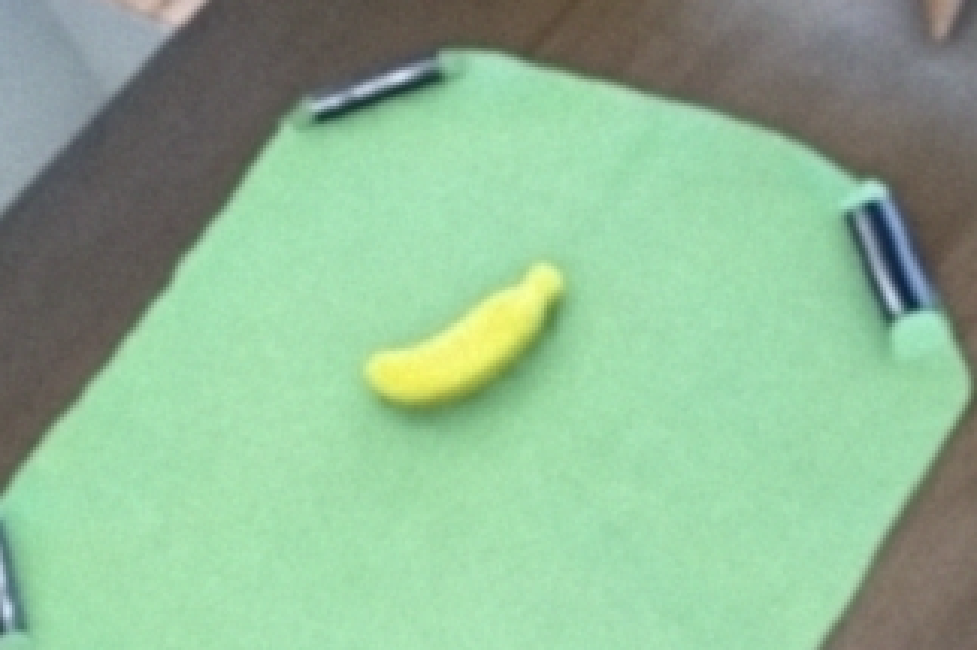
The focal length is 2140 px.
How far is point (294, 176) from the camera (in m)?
0.81
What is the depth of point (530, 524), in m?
0.69
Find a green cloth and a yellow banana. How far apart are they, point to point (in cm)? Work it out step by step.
Green cloth: at (161, 566), depth ≈ 73.3 cm
Yellow banana: at (491, 355), depth ≈ 71.2 cm
Gap in the image plane ≈ 13.2 cm
Depth gap = 73.3 - 71.2 = 2.1 cm
Total distance = √(gap in the image plane² + depth gap²) = √(13.2² + 2.1²) = 13.4 cm
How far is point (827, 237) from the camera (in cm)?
70.7
